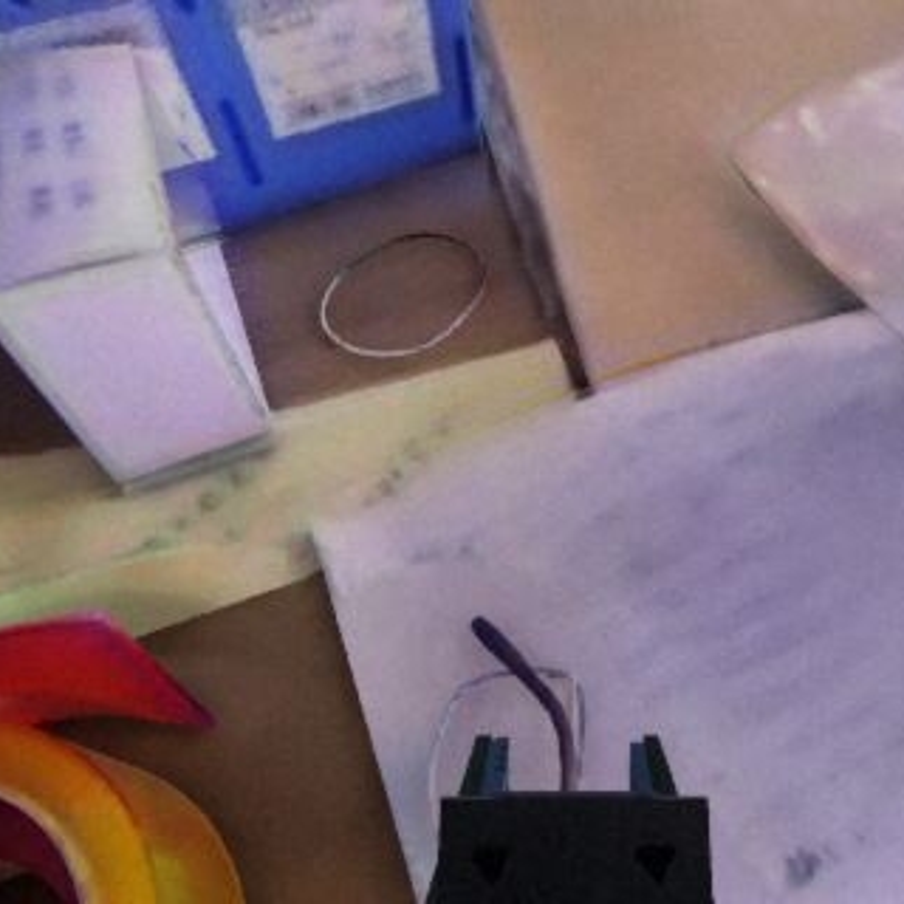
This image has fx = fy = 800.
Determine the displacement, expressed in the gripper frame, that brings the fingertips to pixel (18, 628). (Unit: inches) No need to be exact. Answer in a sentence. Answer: Seen from the gripper's frame, the fingertips reach pixel (18, 628) by moving 5 inches to the left, 1 inch up and 0 inches forward.
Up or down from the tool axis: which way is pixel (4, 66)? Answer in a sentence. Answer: In the end effector's frame, the vertical direction toward pixel (4, 66) is up.
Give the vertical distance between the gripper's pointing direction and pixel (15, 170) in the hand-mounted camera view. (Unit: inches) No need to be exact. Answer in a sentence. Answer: In the gripper's frame, pixel (15, 170) sits relative to its pointing line, up or down, at 6 inches up.
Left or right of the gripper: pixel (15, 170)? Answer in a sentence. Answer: To grasp pixel (15, 170), the jaws have to slide left.
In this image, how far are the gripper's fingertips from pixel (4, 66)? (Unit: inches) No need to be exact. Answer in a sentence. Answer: The separation between the fingertips and pixel (4, 66) measures 11 inches.
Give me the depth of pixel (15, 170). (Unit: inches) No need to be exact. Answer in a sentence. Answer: In camera coordinates, pixel (15, 170) has a depth of 9 inches.
